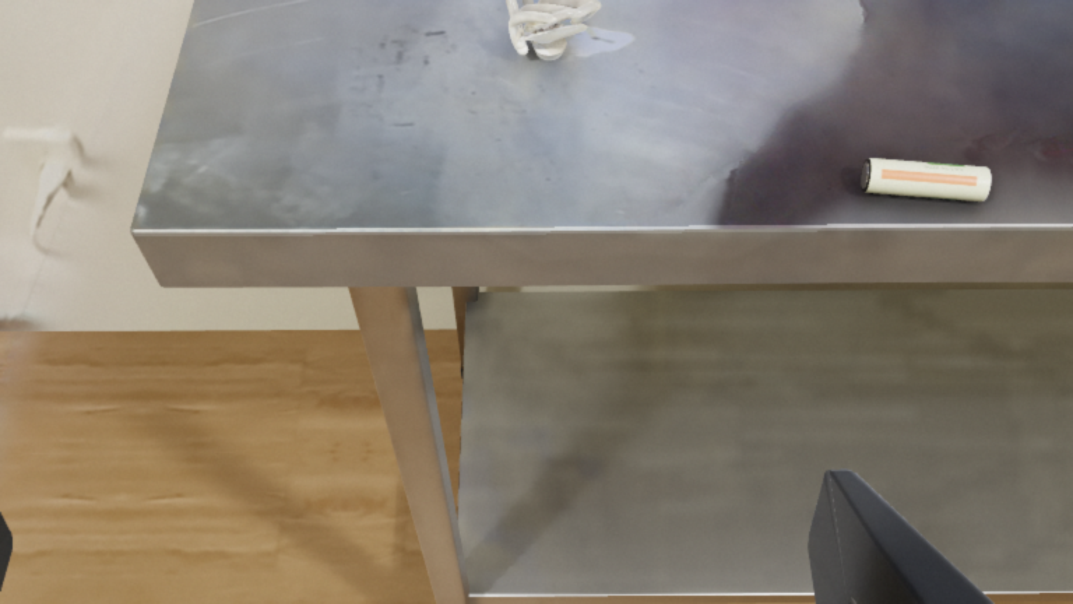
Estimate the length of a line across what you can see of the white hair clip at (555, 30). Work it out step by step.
Actual span ≈ 3.5 cm
Opposite edges: (508, 30), (585, 30)
Span in the image = 585 - 508 = 77 px
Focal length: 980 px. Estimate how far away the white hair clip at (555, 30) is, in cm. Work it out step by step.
Depth = focal length * actual span / span in the image = 980 * 3.5 / 77 = 44.5 cm
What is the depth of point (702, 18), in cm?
46.9
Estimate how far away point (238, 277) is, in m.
0.42
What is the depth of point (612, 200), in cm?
40.6
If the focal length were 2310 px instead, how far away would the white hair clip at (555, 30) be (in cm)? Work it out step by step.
Depth = focal length * actual span / span in the image = 2310 * 3.5 / 77 = 105.0 cm
